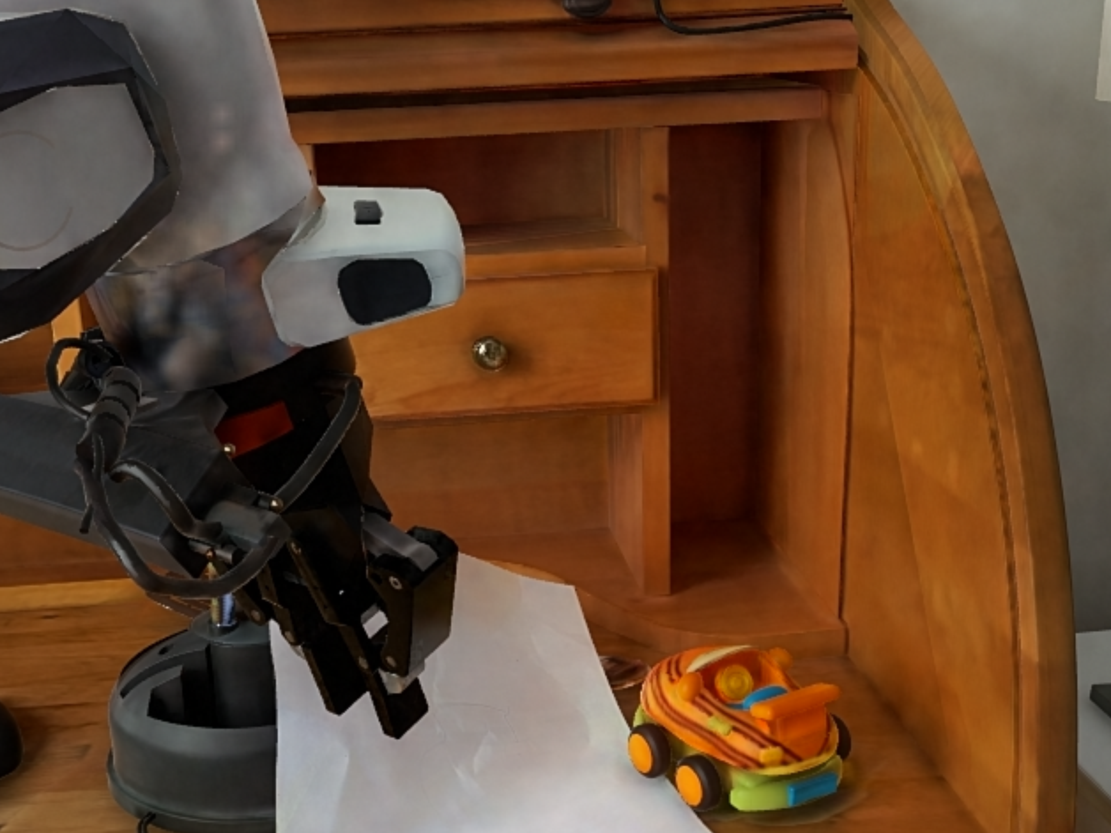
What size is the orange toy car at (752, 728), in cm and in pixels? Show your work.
Physical size ≈ 11.3 cm
Endpoints: (633, 728), (847, 728)
Size in the image = 847 - 633 = 214 px
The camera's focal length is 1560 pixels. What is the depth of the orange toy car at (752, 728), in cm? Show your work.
Distance = focal length × physical size / size in the image = 1560 × 11.3 / 214 = 82.4 cm
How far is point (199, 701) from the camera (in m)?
0.820
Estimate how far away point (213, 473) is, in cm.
47.4
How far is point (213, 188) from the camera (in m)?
0.498
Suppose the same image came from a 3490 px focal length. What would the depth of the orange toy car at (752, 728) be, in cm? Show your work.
Distance = focal length × physical size / size in the image = 3490 × 11.3 / 214 = 184.3 cm
